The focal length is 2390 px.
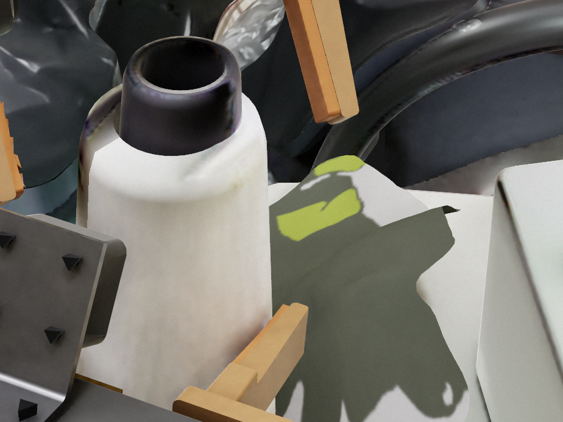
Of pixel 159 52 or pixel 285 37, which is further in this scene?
pixel 285 37

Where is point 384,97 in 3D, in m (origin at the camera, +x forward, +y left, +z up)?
(1.034, -0.044, 0.049)

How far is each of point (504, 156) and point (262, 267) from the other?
563 mm

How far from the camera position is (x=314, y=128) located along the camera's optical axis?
107.7cm

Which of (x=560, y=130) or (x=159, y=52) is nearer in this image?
(x=159, y=52)

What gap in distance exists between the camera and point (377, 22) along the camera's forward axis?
102.3cm

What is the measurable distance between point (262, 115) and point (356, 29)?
10.3cm

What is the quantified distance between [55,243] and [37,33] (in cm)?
87.0

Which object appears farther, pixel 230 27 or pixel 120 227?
pixel 230 27

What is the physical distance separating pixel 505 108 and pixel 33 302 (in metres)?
0.636

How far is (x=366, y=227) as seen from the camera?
2.992 ft

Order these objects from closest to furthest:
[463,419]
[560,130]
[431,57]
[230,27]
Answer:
[463,419]
[431,57]
[560,130]
[230,27]

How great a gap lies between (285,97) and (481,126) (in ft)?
0.313

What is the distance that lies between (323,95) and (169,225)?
48mm

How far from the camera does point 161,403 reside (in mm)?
569

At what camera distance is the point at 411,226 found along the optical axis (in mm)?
754

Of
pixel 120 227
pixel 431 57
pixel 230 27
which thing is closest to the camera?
pixel 120 227

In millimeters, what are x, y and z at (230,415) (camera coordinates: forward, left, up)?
(513, 11, -44)

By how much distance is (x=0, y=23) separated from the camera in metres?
0.773

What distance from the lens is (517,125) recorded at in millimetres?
1113

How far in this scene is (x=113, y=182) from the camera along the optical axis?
534 mm

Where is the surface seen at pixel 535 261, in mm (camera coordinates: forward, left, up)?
(800, -85, -17)

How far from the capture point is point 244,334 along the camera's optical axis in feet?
1.858
